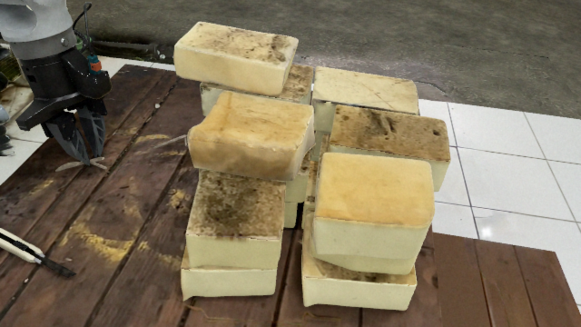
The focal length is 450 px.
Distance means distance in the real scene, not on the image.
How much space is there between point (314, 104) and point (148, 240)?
0.903 ft

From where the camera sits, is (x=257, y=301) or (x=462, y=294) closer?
(x=257, y=301)

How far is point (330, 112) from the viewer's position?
0.598 m

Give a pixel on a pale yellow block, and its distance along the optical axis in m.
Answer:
[317, 289], 0.499 m

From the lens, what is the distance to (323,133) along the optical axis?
62.8cm

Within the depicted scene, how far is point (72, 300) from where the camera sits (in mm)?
500

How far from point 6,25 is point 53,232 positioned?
10.14 inches

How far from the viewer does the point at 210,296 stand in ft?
1.685

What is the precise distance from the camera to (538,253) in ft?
3.333

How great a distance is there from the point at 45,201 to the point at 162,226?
0.168 m

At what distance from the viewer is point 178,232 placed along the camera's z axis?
58.9 centimetres

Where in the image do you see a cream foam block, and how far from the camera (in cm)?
(249, 54), 57.0 cm

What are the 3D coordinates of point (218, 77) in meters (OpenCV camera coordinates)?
(-0.094, -0.112, 0.592)

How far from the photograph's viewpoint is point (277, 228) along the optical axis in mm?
474

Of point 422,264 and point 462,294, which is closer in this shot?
point 422,264

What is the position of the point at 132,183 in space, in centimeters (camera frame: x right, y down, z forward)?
(-22.8, 3.0, 65.4)

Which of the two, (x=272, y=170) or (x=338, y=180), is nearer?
(x=338, y=180)

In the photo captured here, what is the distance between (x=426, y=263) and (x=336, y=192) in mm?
205

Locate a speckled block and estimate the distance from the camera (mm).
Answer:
(296, 91), 603 mm

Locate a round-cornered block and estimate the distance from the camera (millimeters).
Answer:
[353, 215], 427 millimeters

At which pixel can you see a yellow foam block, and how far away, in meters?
[269,143], 0.505 meters

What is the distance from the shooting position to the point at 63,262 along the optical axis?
0.538 metres
